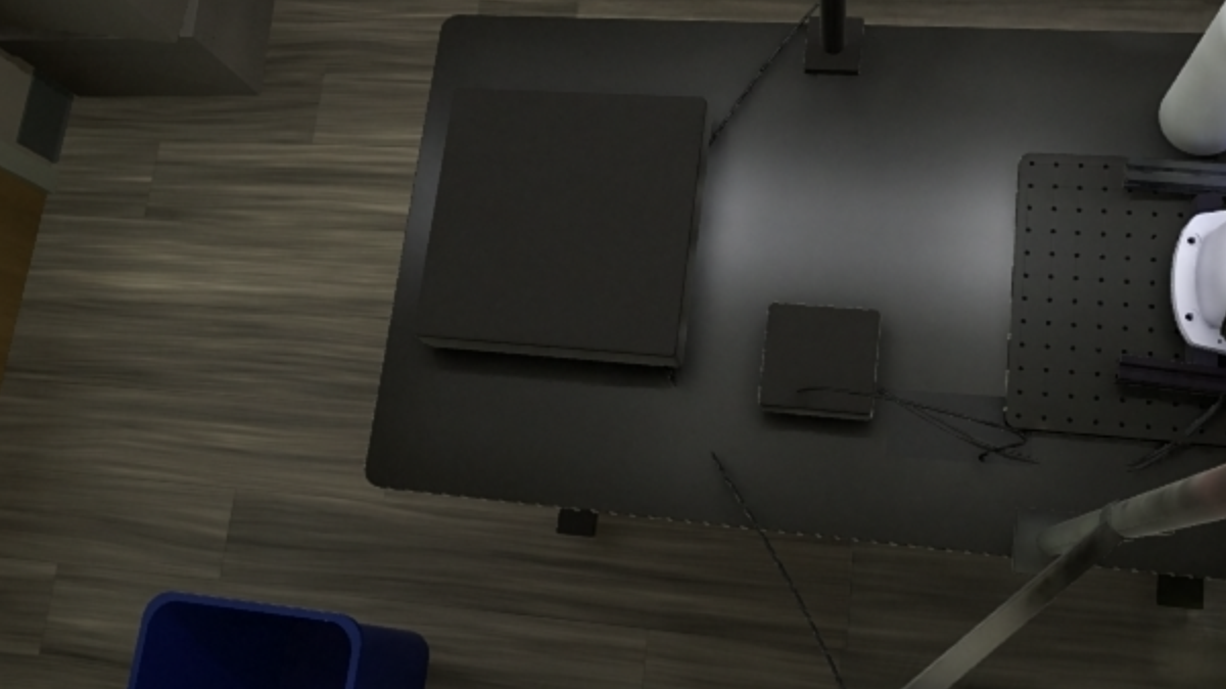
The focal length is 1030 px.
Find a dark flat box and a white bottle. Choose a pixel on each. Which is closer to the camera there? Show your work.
Dark flat box: at (591, 195), depth ≈ 114.6 cm
White bottle: at (1200, 113), depth ≈ 103.3 cm
Comparison: 103.3 < 114.6
Closer to the camera: white bottle
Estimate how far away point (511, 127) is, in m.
1.18
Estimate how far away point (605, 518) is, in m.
1.94
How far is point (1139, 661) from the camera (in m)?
1.75
